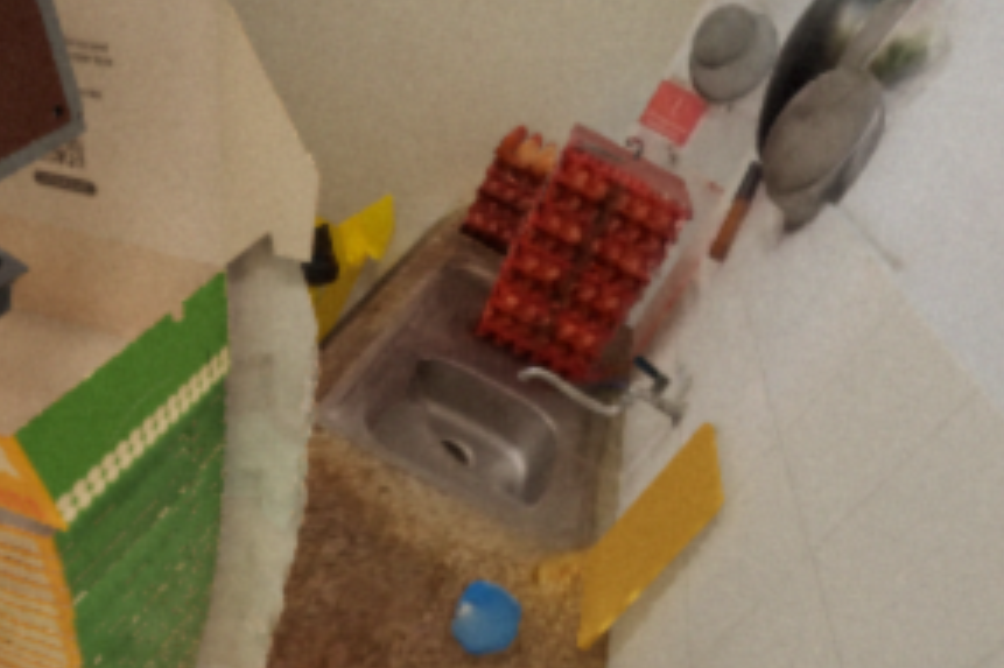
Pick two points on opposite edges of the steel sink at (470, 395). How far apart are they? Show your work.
Real size ≈ 47.0 cm
Edge pixels: (370, 344), (587, 455)
Size in pixels = √((587 − 370)² + (455 − 344)²) = 244 px
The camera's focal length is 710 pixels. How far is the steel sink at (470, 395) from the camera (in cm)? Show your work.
Depth = focal length × real size ÷ size in pixels = 710 × 47.0 ÷ 244 = 136.8 cm
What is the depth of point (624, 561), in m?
1.006
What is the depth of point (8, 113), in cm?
20.0
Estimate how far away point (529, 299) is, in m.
1.528
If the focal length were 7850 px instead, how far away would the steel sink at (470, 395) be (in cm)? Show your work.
Depth = focal length × real size ÷ size in pixels = 7850 × 47.0 ÷ 244 = 1512.1 cm
